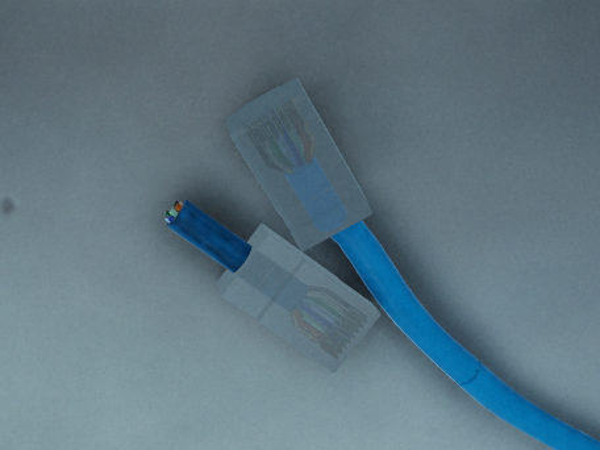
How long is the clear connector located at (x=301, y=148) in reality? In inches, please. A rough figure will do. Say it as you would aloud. one inch
